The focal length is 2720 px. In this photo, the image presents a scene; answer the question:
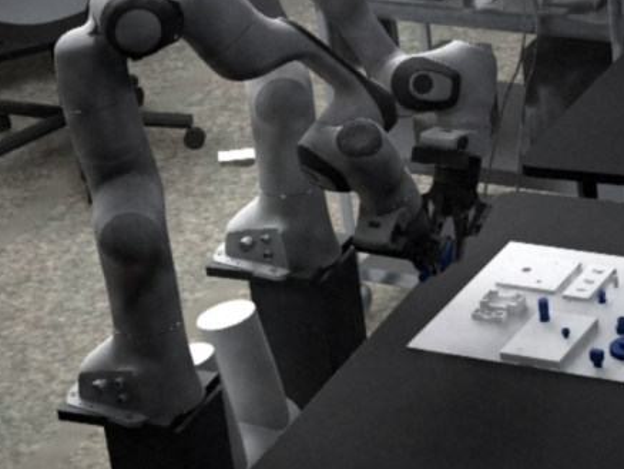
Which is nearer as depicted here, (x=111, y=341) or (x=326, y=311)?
(x=111, y=341)

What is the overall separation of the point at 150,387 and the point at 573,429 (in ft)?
2.173

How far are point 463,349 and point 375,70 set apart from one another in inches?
18.83

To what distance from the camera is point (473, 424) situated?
4146 millimetres

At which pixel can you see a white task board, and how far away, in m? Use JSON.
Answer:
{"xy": [577, 277], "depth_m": 4.501}

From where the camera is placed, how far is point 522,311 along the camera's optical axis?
4.437m

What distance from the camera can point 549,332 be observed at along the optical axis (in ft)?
14.209

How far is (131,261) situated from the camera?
4078 millimetres

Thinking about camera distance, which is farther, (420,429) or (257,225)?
(257,225)

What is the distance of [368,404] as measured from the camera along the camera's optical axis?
4241 mm

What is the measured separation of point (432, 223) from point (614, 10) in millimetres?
1170

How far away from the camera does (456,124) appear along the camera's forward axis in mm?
4336

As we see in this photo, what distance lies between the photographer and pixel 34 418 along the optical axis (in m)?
5.870

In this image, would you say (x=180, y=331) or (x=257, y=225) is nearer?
(x=180, y=331)

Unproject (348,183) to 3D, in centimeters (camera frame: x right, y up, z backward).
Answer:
(5.5, 7.8, -414.0)

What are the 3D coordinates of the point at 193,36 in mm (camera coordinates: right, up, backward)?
(-176, 293, -4033)

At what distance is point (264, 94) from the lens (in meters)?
4.448

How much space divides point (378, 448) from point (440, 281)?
0.537 metres
